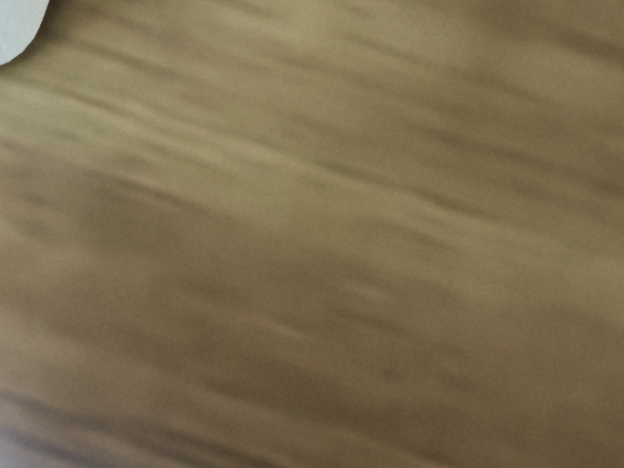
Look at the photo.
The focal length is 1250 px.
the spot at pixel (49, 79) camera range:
7.4 inches
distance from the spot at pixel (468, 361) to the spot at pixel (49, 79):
3.0 inches
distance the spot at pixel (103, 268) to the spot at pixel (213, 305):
0.7 inches
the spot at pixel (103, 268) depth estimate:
7.3 inches
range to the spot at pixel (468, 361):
7.3 inches
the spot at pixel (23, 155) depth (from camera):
7.3 inches
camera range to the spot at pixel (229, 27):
7.5 inches
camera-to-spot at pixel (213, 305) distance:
7.3 inches
